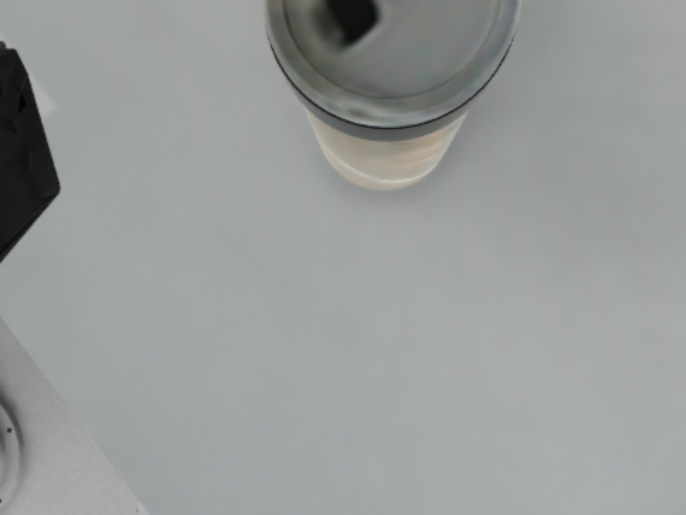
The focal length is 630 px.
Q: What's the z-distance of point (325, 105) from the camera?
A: 138 millimetres
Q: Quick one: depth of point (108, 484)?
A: 795 millimetres
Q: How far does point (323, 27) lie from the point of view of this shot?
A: 138 millimetres
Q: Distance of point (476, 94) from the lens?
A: 140 millimetres
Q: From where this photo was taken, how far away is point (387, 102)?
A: 135 millimetres
